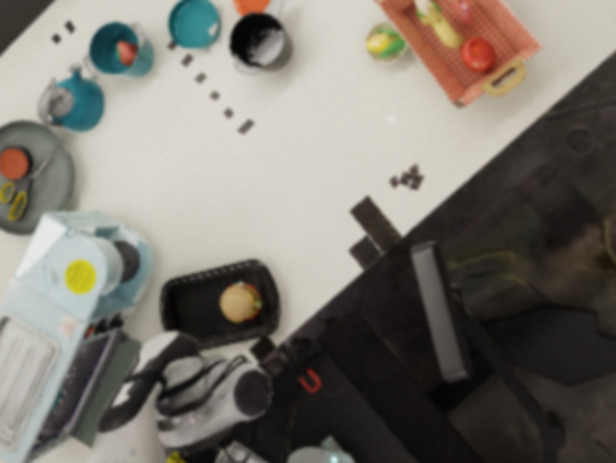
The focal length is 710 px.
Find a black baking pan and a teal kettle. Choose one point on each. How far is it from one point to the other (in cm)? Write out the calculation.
Black baking pan: at (202, 314), depth ≈ 146.8 cm
Teal kettle: at (84, 116), depth ≈ 152.0 cm
Offset in the image plane ≈ 48.7 cm
Depth offset = 152.0 - 146.8 = 5.2 cm
Distance = sqrt(offset in the image plane^2 + depth offset^2) = sqrt(48.7^2 + 5.2^2) = 49.0 cm
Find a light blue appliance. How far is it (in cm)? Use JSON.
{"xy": [96, 268], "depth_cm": 130.6}
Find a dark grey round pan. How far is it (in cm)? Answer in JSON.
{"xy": [44, 140], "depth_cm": 158.3}
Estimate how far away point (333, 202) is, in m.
1.425
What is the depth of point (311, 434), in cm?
138.3
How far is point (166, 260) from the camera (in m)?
1.499
